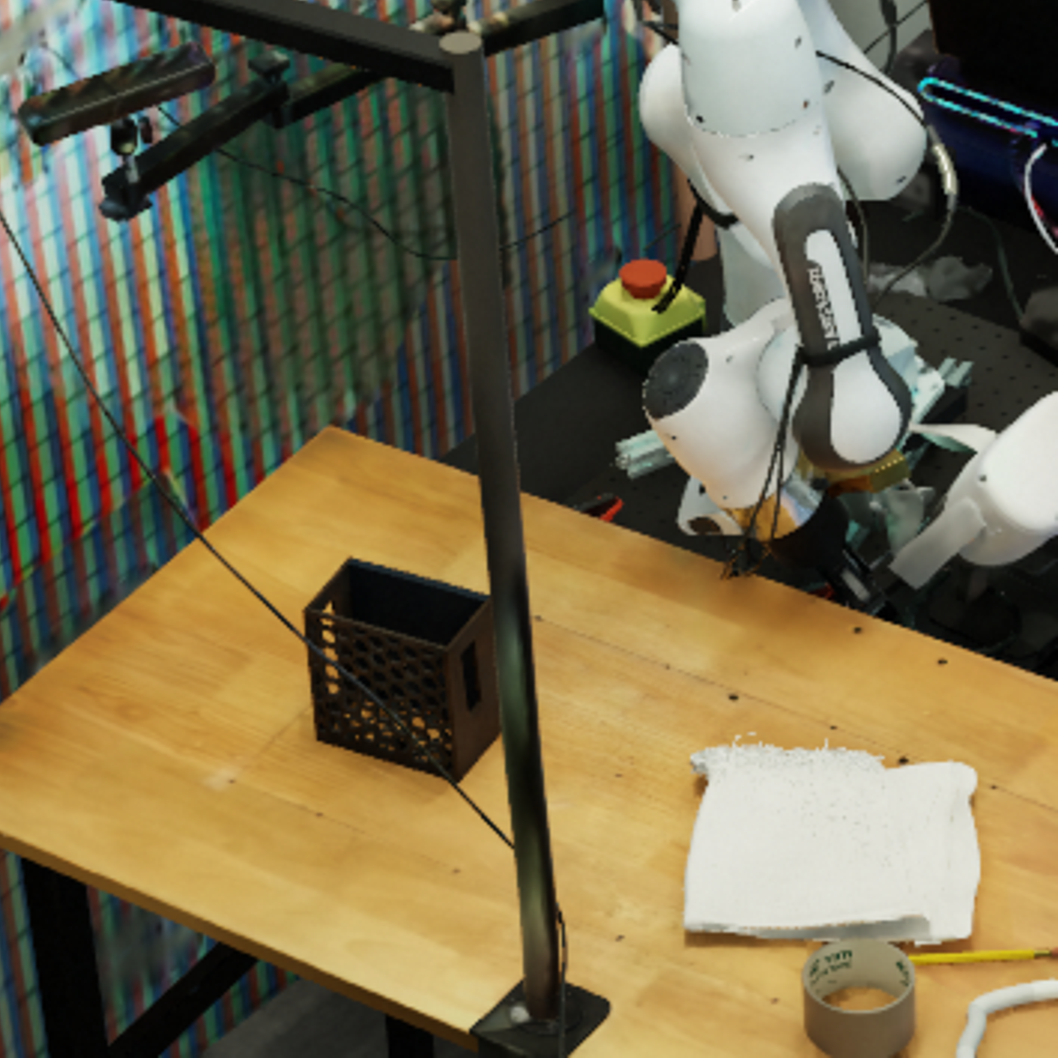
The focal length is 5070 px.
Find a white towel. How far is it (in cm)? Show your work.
Position in the image: (910, 856)
Edges: (693, 834), (980, 849)
Span in the image = sqrt((980 - 693)^2 + (849 - 834)^2) = 287 px
Real span: about 22.1 cm
Distance = focal length * real span / span in the image = 5070 * 22.1 / 287 = 390.4 cm
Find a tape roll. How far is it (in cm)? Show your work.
Position in the image: (841, 1032)
Edges: (804, 998), (917, 998)
Span in the image = 917 - 804 = 113 px
Real span: about 8.3 cm
Distance = focal length * real span / span in the image = 5070 * 8.3 / 113 = 372.4 cm
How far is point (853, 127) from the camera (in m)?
4.25
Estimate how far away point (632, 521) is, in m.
4.51
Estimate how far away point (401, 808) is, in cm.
406.6
